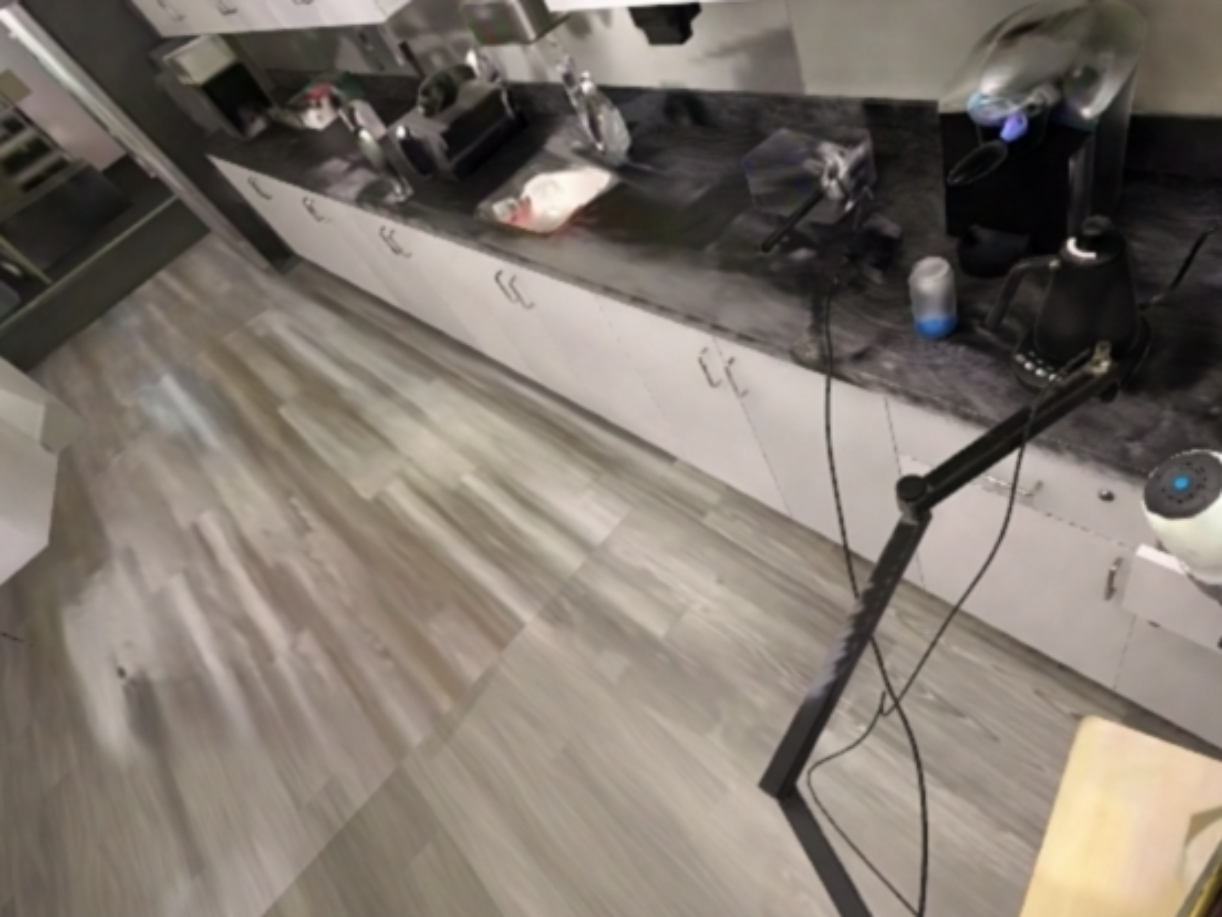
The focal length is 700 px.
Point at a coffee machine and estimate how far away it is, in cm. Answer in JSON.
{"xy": [1050, 142], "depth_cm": 104.5}
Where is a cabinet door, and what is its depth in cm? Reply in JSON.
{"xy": [583, 320], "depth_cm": 192.9}
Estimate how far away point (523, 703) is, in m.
2.076
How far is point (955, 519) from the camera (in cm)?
136.7
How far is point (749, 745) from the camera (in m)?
1.764
